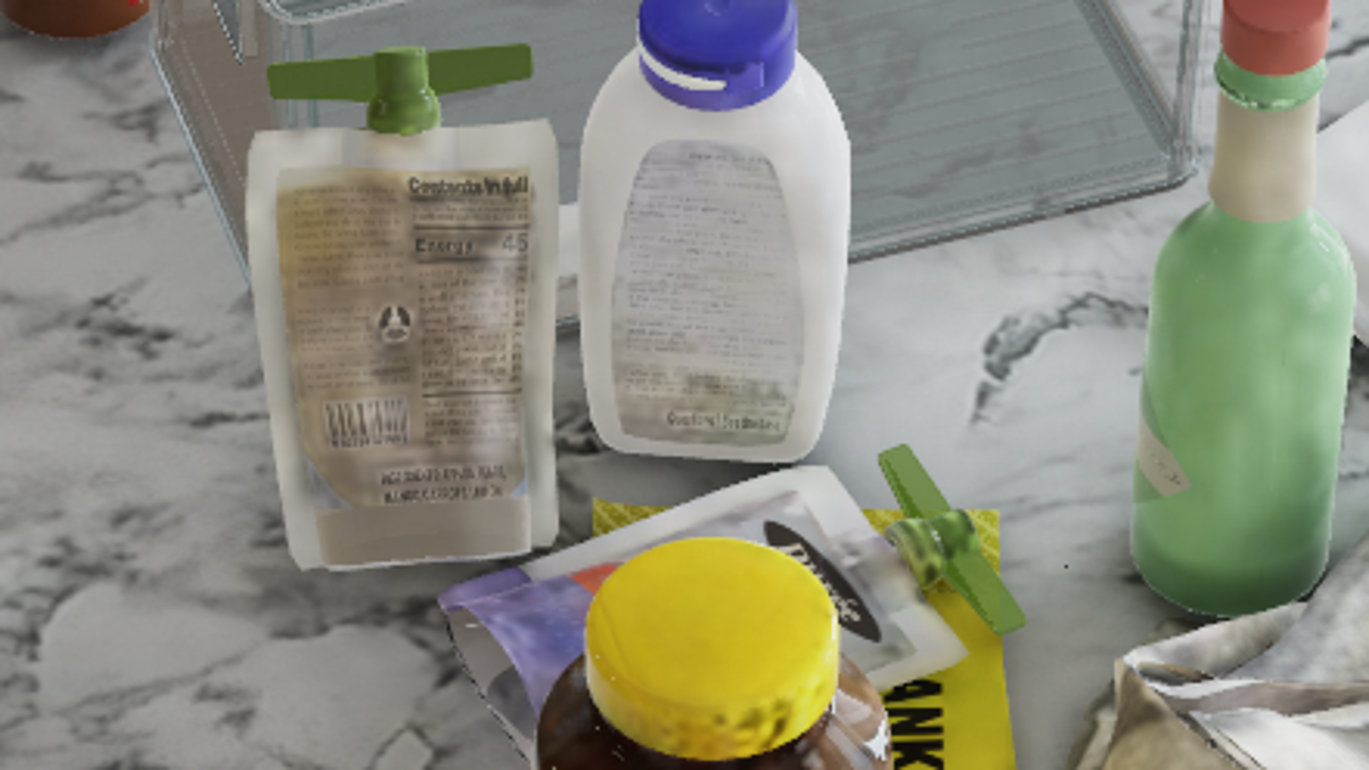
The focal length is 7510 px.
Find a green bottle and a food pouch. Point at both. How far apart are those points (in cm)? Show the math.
Green bottle: pixel (1265, 268), depth ≈ 179.5 cm
Food pouch: pixel (411, 302), depth ≈ 184.8 cm
Difference across the image ≈ 20.4 cm
Depth difference = 184.8 - 179.5 = 5.3 cm
Distance = √(difference across the image² + depth difference²) = √(20.4² + 5.3²) = 21.1 cm
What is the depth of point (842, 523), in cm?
187.4
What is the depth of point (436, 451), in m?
1.858
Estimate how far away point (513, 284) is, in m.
1.858
